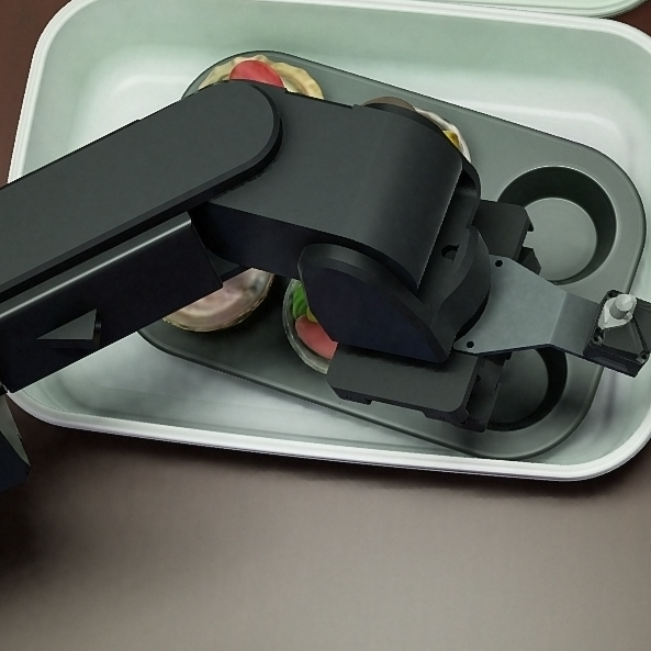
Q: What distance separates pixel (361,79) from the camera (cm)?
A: About 108.7 centimeters
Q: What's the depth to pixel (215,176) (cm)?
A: About 77.2 centimeters
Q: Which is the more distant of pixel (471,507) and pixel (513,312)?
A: Pixel (471,507)
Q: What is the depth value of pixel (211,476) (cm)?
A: About 107.0 centimeters
